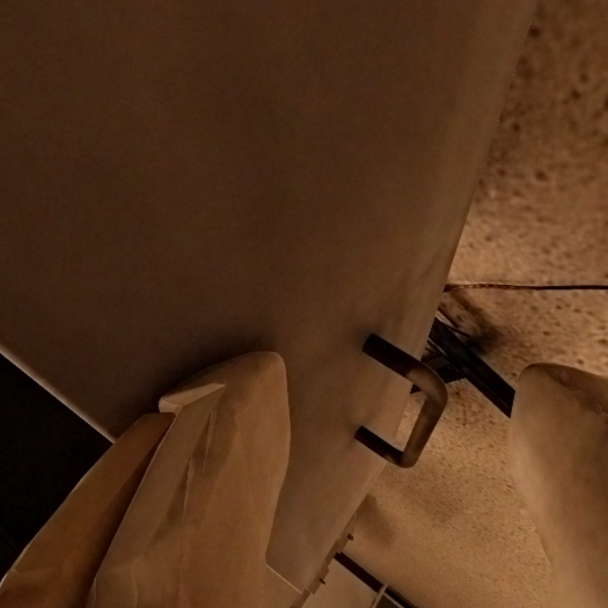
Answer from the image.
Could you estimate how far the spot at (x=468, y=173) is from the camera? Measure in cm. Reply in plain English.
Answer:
The spot at (x=468, y=173) has a depth from the camera of 14.7cm.
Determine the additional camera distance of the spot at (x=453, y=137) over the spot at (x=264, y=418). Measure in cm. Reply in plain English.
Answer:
How much farther the spot at (x=453, y=137) is than the spot at (x=264, y=418) from the camera: 4.7cm.
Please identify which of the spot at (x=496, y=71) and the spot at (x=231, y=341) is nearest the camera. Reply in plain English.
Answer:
Between the spot at (x=496, y=71) and the spot at (x=231, y=341), the one more in the foreground is the spot at (x=231, y=341).
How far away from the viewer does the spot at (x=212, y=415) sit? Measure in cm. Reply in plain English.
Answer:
Seen from the camera, the spot at (x=212, y=415) lies at a depth of 5.6cm.
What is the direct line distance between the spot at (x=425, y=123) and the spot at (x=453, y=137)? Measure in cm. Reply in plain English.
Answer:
The distance separating the spot at (x=425, y=123) and the spot at (x=453, y=137) is roughly 2.4cm.
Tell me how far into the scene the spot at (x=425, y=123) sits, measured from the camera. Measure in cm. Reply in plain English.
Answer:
The camera sees the spot at (x=425, y=123) at a depth of 9.7cm.
